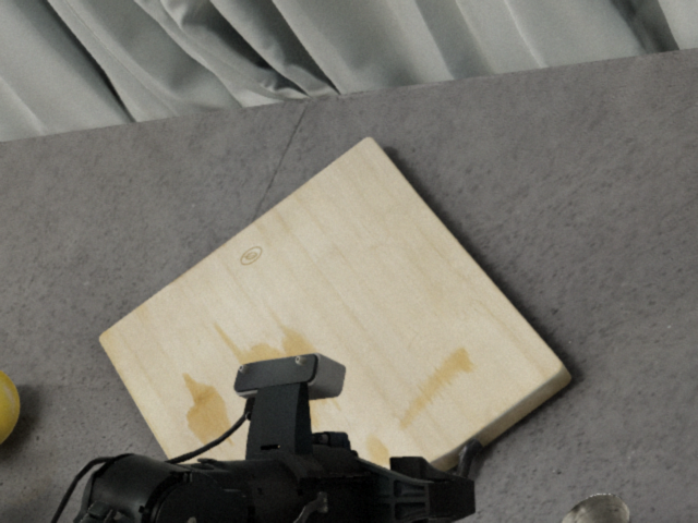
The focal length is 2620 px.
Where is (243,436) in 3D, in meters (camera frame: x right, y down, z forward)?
(-0.079, 0.131, 1.955)

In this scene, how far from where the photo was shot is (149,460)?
1.494 m

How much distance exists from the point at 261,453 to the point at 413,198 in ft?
1.718

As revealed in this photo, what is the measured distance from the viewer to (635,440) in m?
1.780

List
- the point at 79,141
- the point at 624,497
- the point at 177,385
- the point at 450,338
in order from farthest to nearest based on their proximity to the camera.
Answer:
the point at 79,141
the point at 177,385
the point at 450,338
the point at 624,497

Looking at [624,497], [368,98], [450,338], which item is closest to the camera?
[624,497]

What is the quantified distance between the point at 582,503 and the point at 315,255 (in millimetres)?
513

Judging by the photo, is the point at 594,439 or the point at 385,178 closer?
the point at 594,439

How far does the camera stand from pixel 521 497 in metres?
1.796

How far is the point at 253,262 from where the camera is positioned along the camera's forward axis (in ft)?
6.881

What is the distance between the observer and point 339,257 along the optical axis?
80.53 inches

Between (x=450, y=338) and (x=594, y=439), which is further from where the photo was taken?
(x=450, y=338)

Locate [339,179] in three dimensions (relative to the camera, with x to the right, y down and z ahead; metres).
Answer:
(-0.007, -0.066, 2.115)

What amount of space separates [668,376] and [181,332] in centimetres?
44.7

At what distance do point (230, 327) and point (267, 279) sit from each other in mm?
51

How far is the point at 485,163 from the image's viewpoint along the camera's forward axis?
6.786 ft

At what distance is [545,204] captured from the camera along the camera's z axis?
199.8 centimetres

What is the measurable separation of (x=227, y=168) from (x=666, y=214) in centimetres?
46.5

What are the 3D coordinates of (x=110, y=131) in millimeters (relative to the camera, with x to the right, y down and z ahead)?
(-215, -118, 2370)

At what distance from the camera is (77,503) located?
202.8cm

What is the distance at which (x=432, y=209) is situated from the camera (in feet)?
6.765

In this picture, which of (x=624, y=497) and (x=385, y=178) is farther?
(x=385, y=178)

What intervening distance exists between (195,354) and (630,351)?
382mm
